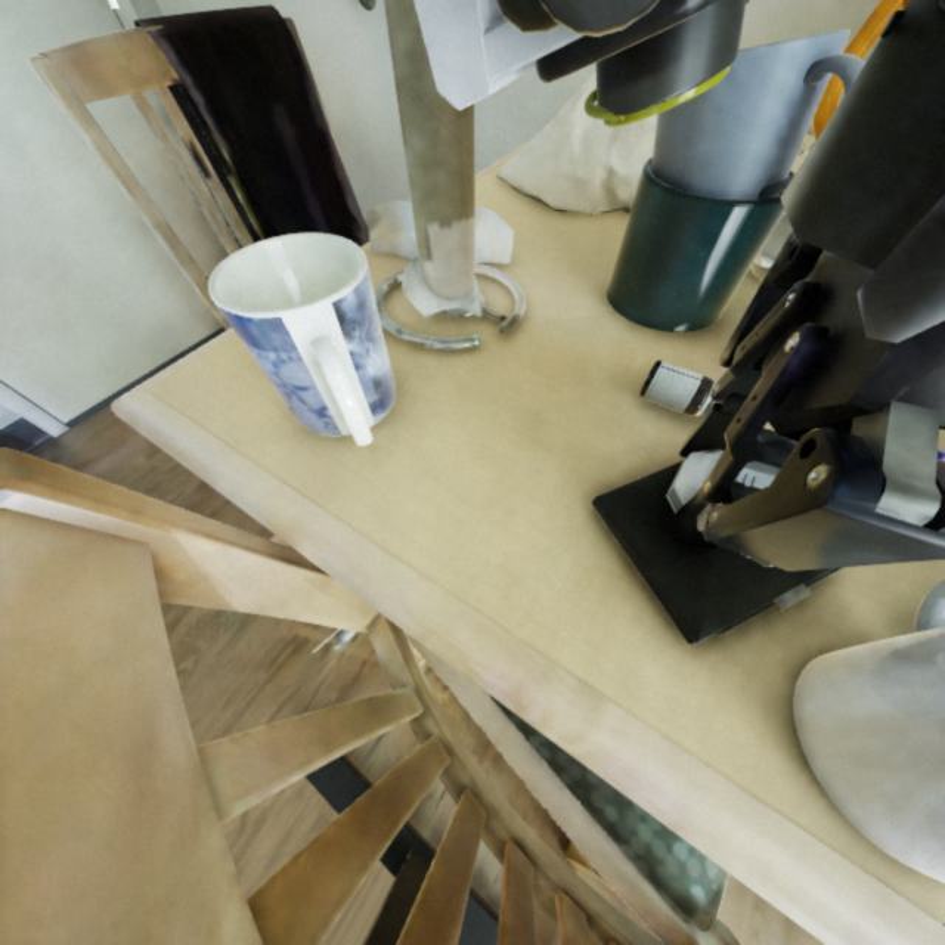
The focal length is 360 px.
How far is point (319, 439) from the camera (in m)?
0.239
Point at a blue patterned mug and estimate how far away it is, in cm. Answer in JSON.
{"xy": [340, 375], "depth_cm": 16.7}
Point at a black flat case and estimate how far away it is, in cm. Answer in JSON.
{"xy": [643, 505], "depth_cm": 18.8}
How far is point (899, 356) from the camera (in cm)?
7.7
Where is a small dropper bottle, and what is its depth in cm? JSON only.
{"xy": [694, 392], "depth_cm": 22.3}
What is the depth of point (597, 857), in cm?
35.5
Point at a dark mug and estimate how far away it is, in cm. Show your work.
Position in the image: (657, 260)
Endpoints: (623, 232), (748, 270)
Apparent size = √((748 - 623)² + (270 - 232)²) = 131 px
True size ≈ 9.3 cm
Distance = focal length × true size / apparent size = 360 × 9.3 / 131 = 25.6 cm
